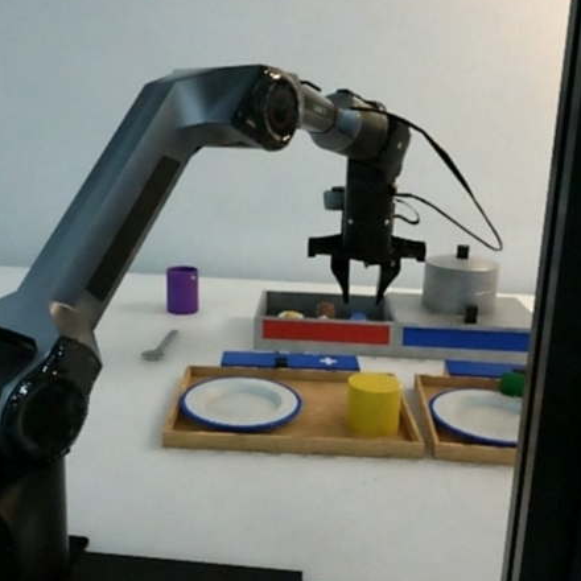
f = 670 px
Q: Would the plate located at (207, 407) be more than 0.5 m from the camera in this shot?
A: Yes
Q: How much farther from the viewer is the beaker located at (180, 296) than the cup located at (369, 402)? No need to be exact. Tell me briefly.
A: About 0.36 m.
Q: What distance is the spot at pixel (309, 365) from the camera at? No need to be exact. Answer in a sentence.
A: It's roughly 0.77 m from the lens.
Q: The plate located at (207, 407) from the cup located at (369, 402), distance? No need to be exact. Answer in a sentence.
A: They're about 0.17 m apart.
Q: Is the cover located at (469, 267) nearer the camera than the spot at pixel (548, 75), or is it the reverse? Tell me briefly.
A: The cover located at (469, 267), I think.
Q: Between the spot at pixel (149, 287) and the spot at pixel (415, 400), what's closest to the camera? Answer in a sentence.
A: The spot at pixel (415, 400) is nearer the lens.
